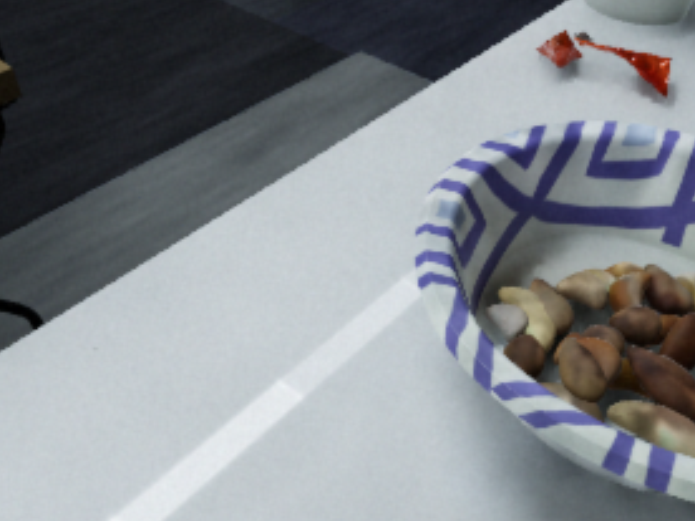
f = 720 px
How far is the red wrapped candy at x=658, y=79 from where the picture was taken?
=> Roughly 0.338 meters
I'm trying to figure out if the spot at pixel x=175, y=376 or the spot at pixel x=300, y=245 is closer to the camera. Which?
=> The spot at pixel x=175, y=376
Is it the spot at pixel x=678, y=295 or the spot at pixel x=401, y=240 that's closer to the camera?
=> The spot at pixel x=678, y=295
What depth does the camera see the spot at pixel x=512, y=489 at?
=> Roughly 0.183 meters
Can you tell if the spot at pixel x=157, y=315 is more than 0.1 meters away from the camera? True or false?
=> True
Can you estimate how far the red wrapped candy at x=658, y=79 is from the spot at pixel x=512, y=489?
=> Roughly 0.232 meters
Tell me the distance from the camera to the spot at pixel x=557, y=202.
=> Roughly 0.251 meters
So how far is the spot at pixel x=678, y=295 from the spot at pixel x=175, y=376?
=> Roughly 0.157 meters
